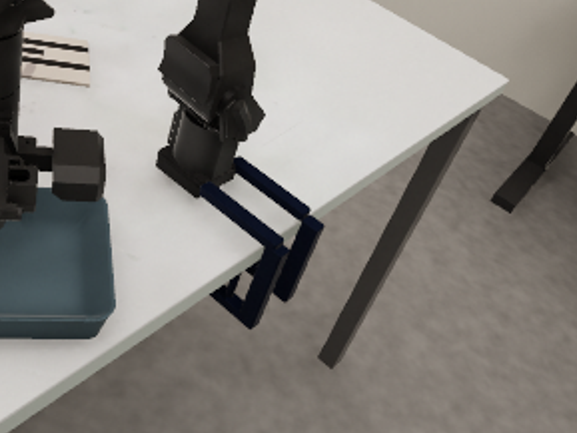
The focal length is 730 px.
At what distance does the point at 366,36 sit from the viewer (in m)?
1.15

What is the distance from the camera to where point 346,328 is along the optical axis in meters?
1.52

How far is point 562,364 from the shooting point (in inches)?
72.14

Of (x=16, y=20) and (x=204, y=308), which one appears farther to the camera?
(x=204, y=308)

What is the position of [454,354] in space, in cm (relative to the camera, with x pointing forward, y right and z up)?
(174.5, 37.9, -31.6)

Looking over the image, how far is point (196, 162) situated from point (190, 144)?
20 mm

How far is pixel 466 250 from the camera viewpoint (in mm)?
2055

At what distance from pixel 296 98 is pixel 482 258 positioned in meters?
1.25

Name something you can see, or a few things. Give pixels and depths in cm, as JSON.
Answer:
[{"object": "flat beige square", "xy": [72, 56], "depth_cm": 85.7}]

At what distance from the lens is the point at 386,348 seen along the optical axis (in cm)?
169.3

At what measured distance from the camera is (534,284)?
203.3cm

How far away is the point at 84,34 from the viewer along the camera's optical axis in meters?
0.91

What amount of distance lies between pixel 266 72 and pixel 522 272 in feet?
4.31

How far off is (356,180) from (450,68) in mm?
391

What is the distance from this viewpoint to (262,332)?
63.56 inches

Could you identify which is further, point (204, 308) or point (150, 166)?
point (204, 308)

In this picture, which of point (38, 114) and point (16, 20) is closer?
point (16, 20)

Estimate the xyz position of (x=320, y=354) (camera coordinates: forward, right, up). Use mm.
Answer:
(1597, 66, -294)
